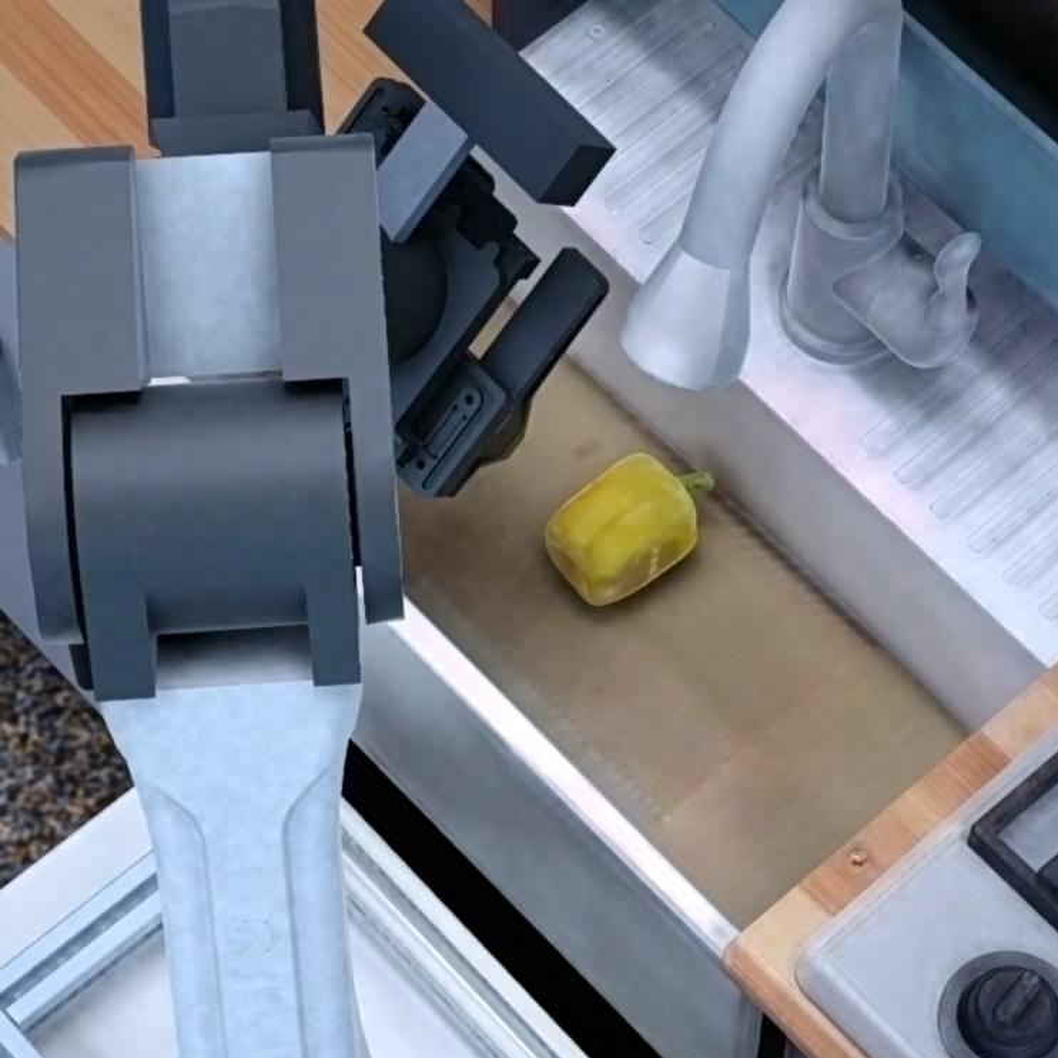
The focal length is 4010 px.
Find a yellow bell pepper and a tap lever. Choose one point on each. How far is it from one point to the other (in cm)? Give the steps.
Yellow bell pepper: pixel (632, 515), depth ~ 151.1 cm
Tap lever: pixel (917, 321), depth ~ 142.7 cm
Gap across the image ~ 12.4 cm
Depth gap = 151.1 - 142.7 = 8.4 cm
Distance = sqrt(gap across the image**2 + depth gap**2) = sqrt(12.4**2 + 8.4**2) = 15.0 cm
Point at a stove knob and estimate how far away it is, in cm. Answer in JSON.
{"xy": [1015, 1023], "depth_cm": 133.7}
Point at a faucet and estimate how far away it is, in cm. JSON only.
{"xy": [670, 308], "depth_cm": 128.8}
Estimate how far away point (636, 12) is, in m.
1.552
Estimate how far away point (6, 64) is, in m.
1.530
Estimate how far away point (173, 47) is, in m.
1.272
